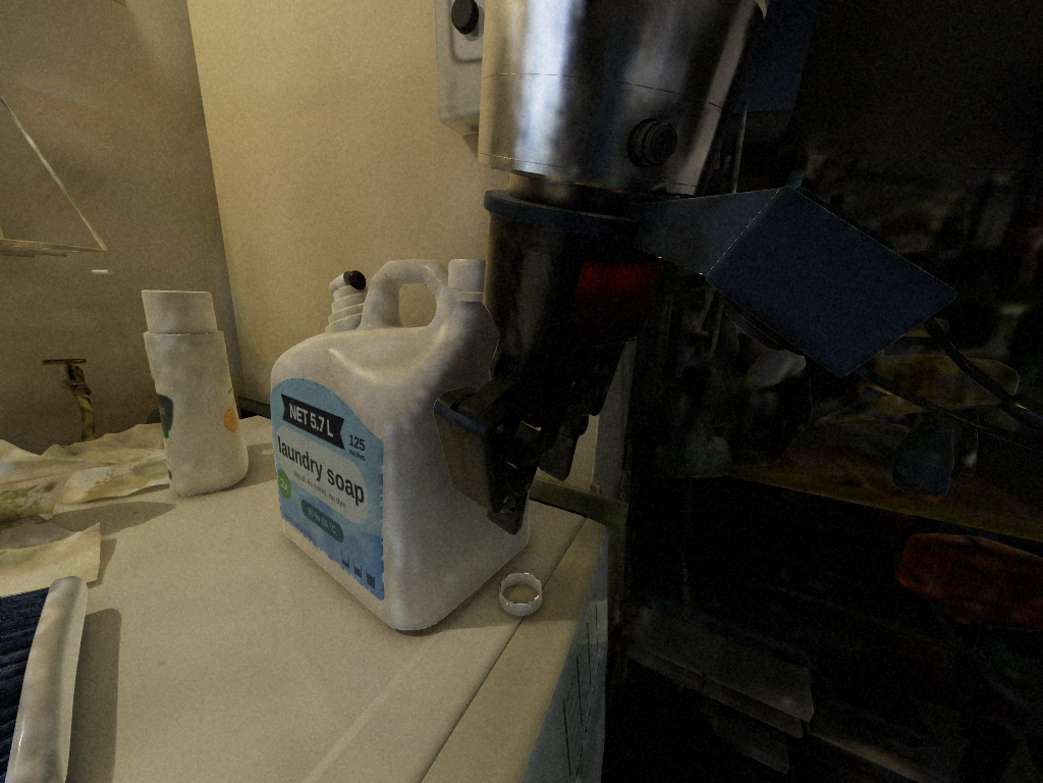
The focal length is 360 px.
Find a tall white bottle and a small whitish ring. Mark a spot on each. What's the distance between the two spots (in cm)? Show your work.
Tall white bottle: pixel (188, 429), depth ≈ 40.6 cm
Small whitish ring: pixel (520, 595), depth ≈ 29.0 cm
Gap across the image ≈ 38.9 cm
Depth gap = 40.6 − 29.0 = 11.6 cm
Distance = √(gap across the image² + depth gap²) = √(38.9² + 11.6²) = 40.6 cm
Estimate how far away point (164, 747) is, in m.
0.19
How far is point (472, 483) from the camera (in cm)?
15.9
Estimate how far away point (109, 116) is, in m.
0.67
